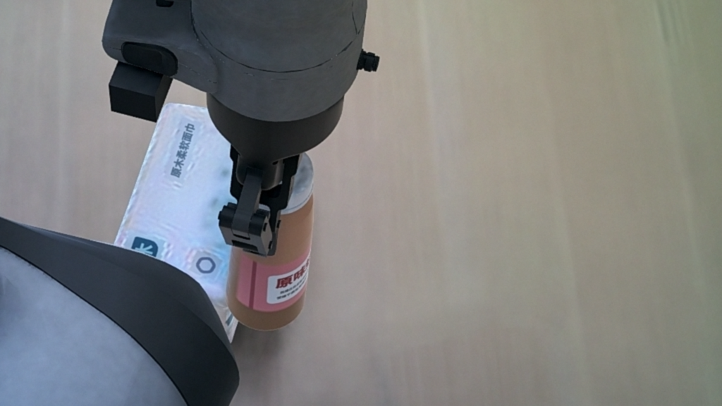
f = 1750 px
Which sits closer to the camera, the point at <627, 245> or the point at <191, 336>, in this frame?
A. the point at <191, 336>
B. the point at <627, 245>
A.
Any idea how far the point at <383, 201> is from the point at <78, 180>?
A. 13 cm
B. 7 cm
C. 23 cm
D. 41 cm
C.
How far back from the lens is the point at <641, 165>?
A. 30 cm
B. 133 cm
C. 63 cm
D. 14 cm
B.
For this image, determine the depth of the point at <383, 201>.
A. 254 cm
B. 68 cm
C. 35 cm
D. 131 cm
D.
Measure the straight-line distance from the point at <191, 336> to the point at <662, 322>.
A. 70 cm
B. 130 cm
A.
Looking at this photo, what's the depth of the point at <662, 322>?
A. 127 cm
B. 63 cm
A.
